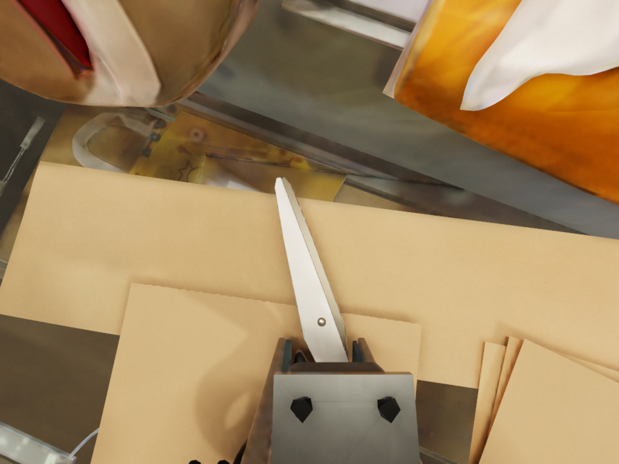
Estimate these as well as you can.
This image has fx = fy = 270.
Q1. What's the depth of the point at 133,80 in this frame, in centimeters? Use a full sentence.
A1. The camera is separated from the point at 133,80 by 14.9 cm.

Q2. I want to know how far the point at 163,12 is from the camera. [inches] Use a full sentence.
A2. From where the picture was taken, the point at 163,12 is about 5.1 in away.

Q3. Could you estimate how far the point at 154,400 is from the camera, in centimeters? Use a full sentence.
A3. In this image, the depth of the point at 154,400 is roughly 16.5 cm.

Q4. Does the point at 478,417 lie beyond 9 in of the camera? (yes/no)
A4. No

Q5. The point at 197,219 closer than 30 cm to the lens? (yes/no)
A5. Yes

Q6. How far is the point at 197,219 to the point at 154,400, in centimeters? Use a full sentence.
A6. The vector from the point at 197,219 to the point at 154,400 has a length of 11.5 cm.

